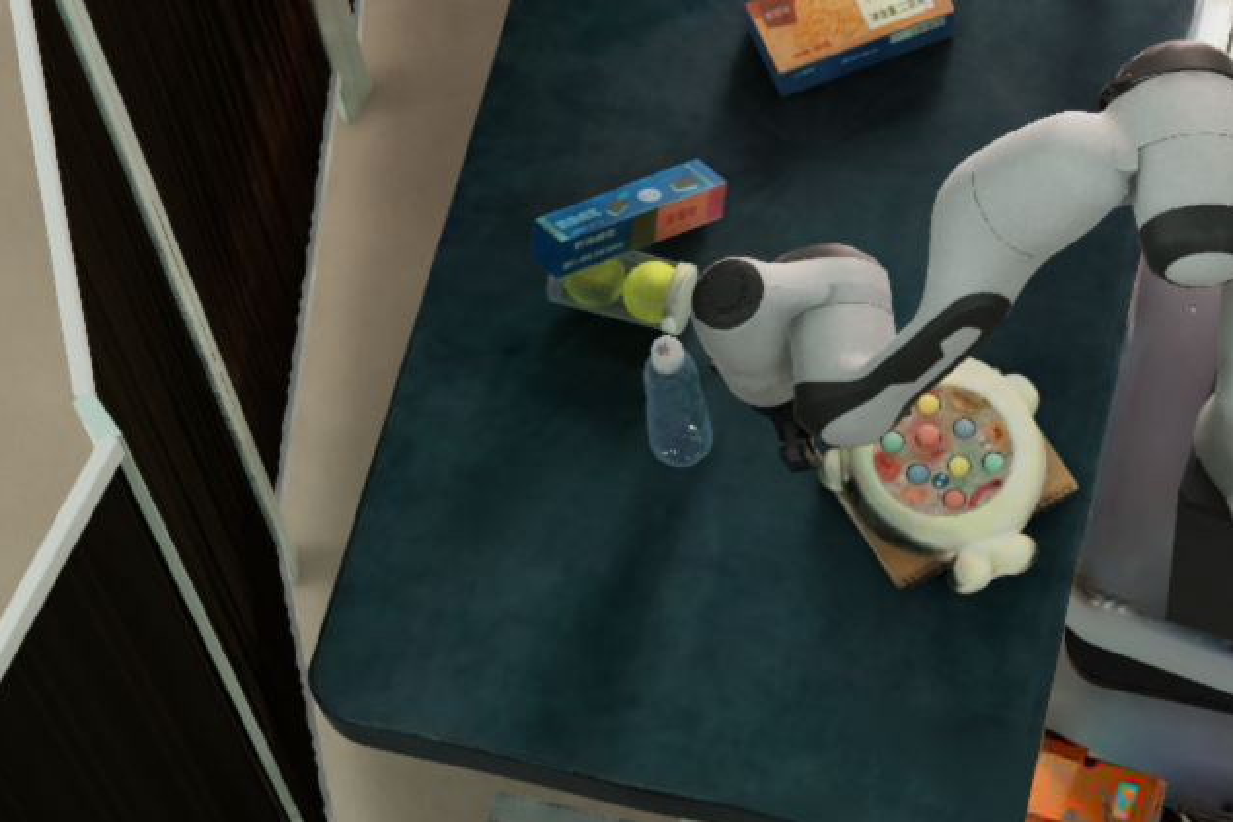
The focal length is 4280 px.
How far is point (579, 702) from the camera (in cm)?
421.4
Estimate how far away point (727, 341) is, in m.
3.88
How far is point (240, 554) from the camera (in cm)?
445.0
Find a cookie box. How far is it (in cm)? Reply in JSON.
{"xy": [571, 226], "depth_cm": 431.7}
